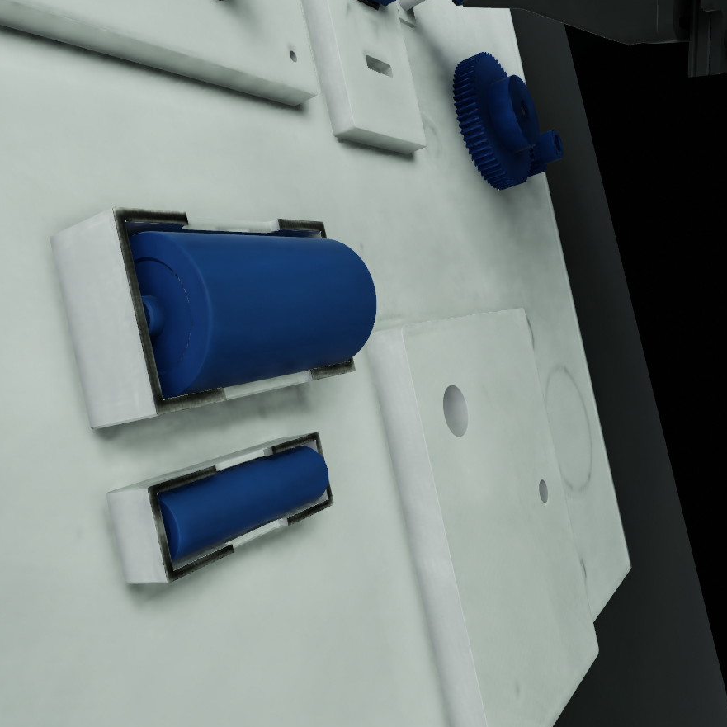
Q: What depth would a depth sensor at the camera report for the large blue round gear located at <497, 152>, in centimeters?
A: ~33.1 cm
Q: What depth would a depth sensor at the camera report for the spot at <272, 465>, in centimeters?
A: ~17.1 cm
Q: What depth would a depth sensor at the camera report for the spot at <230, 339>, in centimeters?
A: ~14.0 cm
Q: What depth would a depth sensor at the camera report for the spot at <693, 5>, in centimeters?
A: ~22.5 cm
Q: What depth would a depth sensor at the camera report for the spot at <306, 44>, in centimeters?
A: ~22.1 cm
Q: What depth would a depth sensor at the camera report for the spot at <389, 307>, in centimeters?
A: ~25.1 cm
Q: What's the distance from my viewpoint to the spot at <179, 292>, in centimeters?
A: ~13.9 cm
